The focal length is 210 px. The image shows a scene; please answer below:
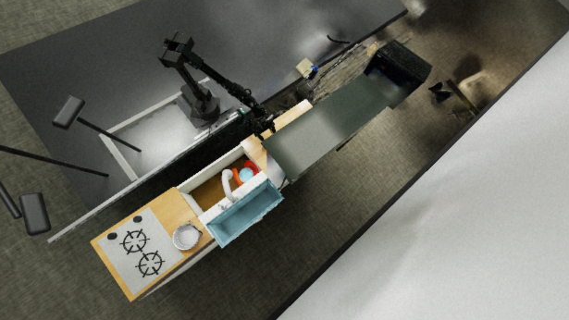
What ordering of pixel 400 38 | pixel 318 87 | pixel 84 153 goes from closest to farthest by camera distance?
pixel 84 153 < pixel 318 87 < pixel 400 38

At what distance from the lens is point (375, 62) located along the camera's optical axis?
148.3 cm

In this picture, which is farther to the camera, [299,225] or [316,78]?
[316,78]

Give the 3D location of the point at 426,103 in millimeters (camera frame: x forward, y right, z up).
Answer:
(1759, 1292, 499)

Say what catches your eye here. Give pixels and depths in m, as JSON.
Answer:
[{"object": "black box", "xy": [414, 67], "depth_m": 1.377}, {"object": "pot", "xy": [179, 240], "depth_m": 0.846}, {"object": "blue bin", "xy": [241, 214], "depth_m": 0.832}]

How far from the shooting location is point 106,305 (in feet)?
4.109

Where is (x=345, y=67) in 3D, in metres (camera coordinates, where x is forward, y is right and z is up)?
(1.797, 0.562, 0.797)

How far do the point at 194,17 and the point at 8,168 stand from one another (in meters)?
1.432

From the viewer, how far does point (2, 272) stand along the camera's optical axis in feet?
4.191

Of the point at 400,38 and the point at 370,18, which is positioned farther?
the point at 400,38

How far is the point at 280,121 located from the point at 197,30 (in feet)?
2.153

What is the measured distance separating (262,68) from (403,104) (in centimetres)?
132.0

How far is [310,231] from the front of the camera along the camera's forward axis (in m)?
1.413

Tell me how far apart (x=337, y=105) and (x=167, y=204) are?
0.753 m

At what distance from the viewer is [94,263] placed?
1.307 m

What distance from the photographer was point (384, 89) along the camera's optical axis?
5.276 feet

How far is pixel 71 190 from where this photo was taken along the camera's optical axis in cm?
140.8

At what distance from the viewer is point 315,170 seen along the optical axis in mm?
1532
